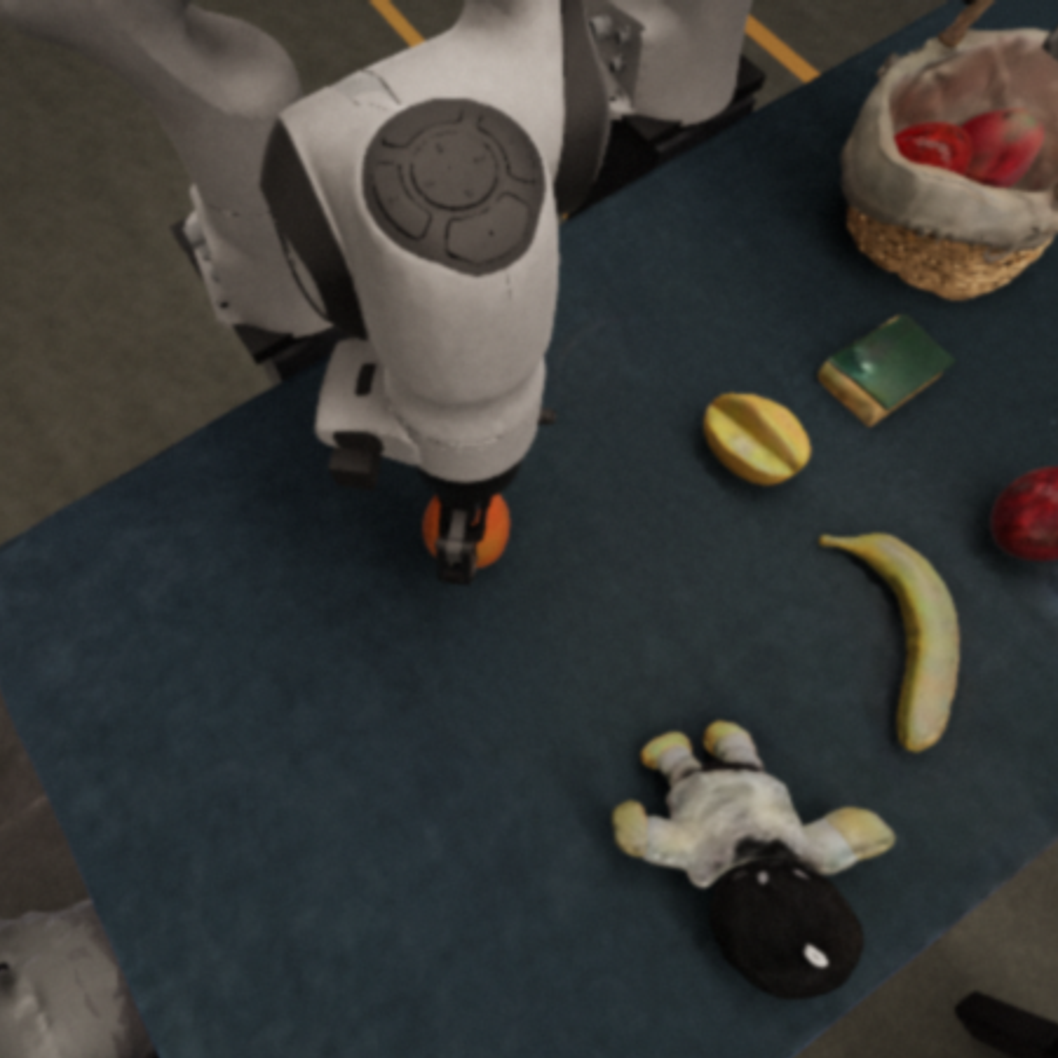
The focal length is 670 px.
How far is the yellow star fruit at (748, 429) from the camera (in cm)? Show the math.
True size ~ 9.3 cm
Opposite edges: (717, 398), (792, 473)
Size in pixels = sqrt((792 - 717)**2 + (473 - 398)**2) = 106 px
Depth = focal length * true size / size in pixels = 670 * 9.3 / 106 = 58.8 cm
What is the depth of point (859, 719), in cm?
55.4
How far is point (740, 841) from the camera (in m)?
0.482
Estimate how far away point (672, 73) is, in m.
0.714
